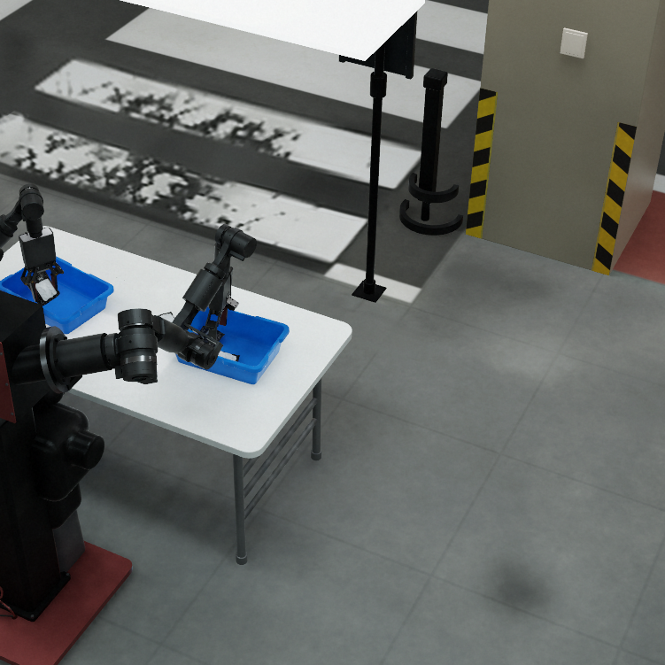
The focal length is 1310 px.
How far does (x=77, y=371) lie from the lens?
126.36 inches

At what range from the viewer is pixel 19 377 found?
3.231 m

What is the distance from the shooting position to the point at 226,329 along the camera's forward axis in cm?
404.0

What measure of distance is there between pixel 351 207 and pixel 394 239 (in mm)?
291

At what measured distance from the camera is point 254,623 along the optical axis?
389.1 centimetres

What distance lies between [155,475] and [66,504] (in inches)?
23.48

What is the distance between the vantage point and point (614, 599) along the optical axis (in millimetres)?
3987

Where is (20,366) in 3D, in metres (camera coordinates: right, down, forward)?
(-0.764, 0.082, 3.220)

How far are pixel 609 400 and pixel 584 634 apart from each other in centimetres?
106.1

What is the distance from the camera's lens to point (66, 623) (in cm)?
383.5

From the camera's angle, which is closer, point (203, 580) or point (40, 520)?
point (40, 520)

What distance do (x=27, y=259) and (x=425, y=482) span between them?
4.877 feet

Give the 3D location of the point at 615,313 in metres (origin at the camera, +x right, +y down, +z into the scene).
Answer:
(1.095, -0.072, 5.075)

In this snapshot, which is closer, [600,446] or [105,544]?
[105,544]

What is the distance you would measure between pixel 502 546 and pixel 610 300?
1393 millimetres

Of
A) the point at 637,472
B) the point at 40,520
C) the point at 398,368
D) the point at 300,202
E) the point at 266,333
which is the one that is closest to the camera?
the point at 40,520

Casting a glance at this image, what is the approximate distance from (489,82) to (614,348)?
111.3cm

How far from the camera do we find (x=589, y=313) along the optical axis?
16.653 feet

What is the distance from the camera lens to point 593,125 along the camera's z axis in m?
4.909

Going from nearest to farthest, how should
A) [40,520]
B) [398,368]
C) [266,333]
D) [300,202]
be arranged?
[40,520] < [266,333] < [398,368] < [300,202]

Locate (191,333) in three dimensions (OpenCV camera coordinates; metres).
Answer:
(-0.378, 0.002, 3.528)

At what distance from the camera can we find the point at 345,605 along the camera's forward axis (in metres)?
3.951

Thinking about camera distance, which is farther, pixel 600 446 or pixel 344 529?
pixel 600 446
